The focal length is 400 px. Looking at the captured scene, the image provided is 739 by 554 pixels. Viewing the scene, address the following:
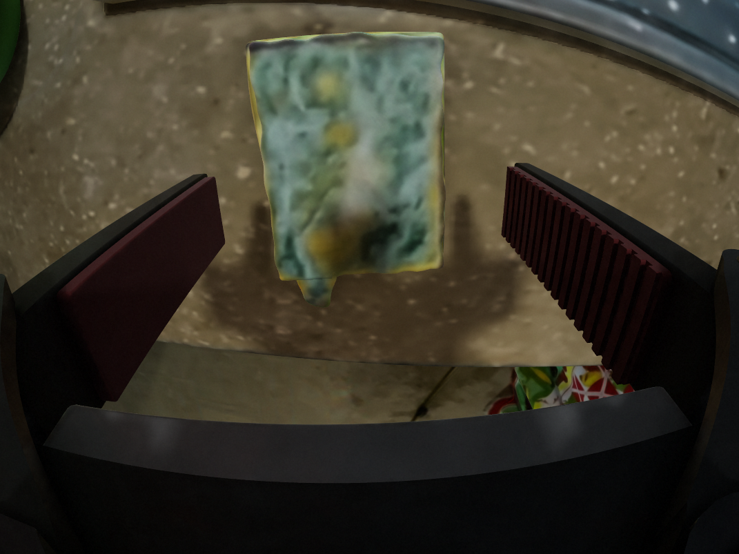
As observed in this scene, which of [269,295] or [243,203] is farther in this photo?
[269,295]

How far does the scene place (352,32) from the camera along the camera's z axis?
0.399ft

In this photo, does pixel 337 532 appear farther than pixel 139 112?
No

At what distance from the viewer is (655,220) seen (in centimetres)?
20.4

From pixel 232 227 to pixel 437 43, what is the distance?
135 mm

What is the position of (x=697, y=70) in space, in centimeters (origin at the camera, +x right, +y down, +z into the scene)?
(17.0, -10.5, 14.0)

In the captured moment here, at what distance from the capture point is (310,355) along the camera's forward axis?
9.58 inches

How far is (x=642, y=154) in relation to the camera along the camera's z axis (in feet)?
0.60

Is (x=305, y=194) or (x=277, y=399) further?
(x=277, y=399)

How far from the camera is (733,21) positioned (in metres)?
0.13

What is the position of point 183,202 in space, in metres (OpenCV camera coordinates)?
(-0.044, -0.017, 0.087)

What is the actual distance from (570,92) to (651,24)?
58 mm

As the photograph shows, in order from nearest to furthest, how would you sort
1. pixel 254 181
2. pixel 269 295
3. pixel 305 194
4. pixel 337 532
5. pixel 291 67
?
pixel 337 532 → pixel 291 67 → pixel 305 194 → pixel 254 181 → pixel 269 295

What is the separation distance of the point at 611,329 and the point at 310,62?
0.12 m

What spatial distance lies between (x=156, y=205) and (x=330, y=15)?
12.8 centimetres

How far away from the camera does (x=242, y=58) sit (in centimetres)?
16.0

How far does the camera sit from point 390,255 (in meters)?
0.16

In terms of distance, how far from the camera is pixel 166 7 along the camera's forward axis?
0.14 m

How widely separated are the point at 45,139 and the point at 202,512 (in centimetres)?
25.0

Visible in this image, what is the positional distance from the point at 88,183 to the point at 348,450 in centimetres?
23.3

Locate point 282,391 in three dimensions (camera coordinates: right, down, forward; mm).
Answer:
(-318, 421, 1416)

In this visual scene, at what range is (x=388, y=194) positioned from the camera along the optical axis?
0.495 feet

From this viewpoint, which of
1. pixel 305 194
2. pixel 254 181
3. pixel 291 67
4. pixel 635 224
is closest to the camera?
pixel 635 224
